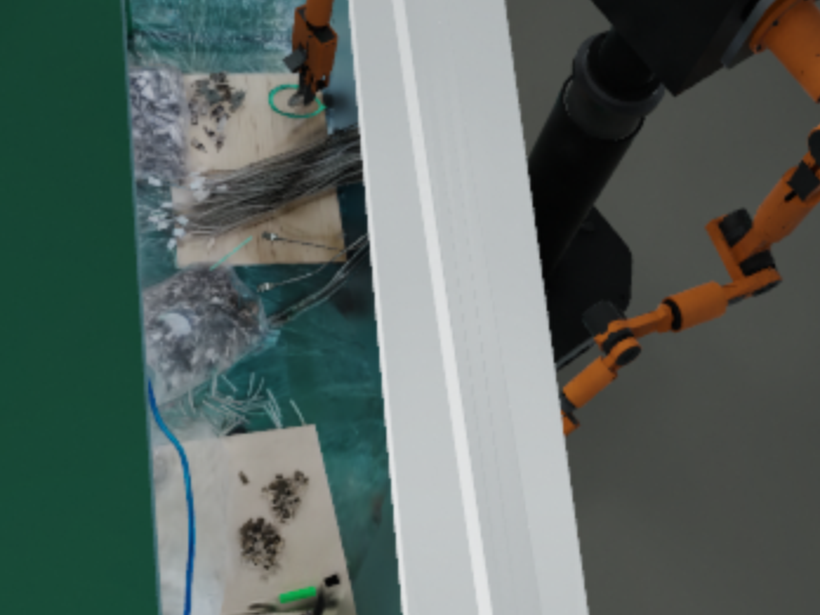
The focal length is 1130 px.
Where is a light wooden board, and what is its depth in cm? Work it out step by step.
Location: (243, 137)
Endpoints: (188, 128), (324, 116)
Size in the image = √((324 − 188)² + (128 − 116)²) = 137 px
True size ≈ 25.1 cm
Depth = focal length × true size / size in the image = 1130 × 25.1 / 137 = 207.0 cm
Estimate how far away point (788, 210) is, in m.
1.69
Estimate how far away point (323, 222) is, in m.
2.06
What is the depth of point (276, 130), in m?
2.10
